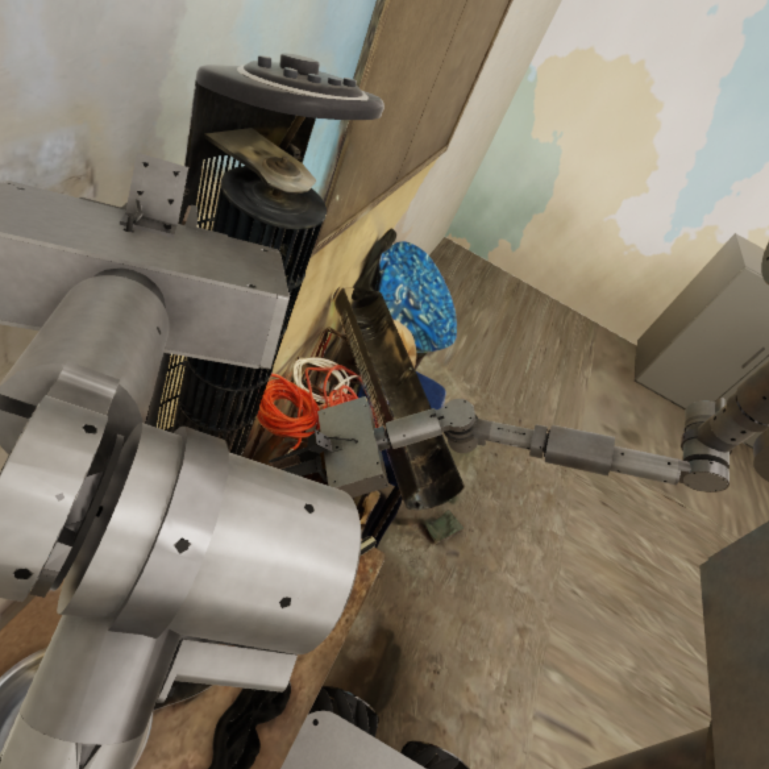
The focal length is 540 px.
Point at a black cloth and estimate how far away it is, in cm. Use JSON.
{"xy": [252, 709], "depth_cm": 72.8}
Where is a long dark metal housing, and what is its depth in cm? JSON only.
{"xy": [371, 333], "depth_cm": 161.2}
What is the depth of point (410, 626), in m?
1.68
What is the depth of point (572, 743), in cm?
161.7
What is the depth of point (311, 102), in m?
0.37
